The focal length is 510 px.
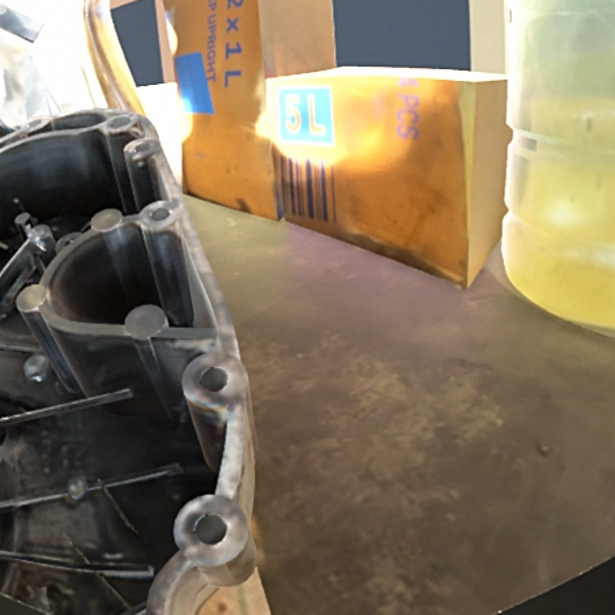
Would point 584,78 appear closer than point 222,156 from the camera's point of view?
Yes

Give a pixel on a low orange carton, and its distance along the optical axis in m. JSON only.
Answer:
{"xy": [379, 154], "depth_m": 0.562}

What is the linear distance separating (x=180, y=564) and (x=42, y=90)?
113.3 cm

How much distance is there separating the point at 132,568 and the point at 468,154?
18.01 inches

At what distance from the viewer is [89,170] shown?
297 mm

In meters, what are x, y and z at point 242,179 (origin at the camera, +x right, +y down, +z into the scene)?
(-0.104, -0.207, 0.796)

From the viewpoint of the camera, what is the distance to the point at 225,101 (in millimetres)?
751

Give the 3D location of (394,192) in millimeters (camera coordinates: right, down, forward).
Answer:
(101, -132, 568)

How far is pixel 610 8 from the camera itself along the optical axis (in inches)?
12.41

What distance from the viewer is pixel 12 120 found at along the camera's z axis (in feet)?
3.467

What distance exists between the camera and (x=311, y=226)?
724 mm

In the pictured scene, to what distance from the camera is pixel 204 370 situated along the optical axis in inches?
6.67

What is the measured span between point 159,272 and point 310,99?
453 millimetres

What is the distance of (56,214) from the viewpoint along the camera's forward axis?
318 mm

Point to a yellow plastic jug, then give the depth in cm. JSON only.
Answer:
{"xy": [609, 193], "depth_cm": 37.6}

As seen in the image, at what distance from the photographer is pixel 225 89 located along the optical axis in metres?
0.740

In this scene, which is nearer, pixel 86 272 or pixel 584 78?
pixel 86 272

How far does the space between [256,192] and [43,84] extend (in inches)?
23.62

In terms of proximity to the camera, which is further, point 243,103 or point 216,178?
point 216,178
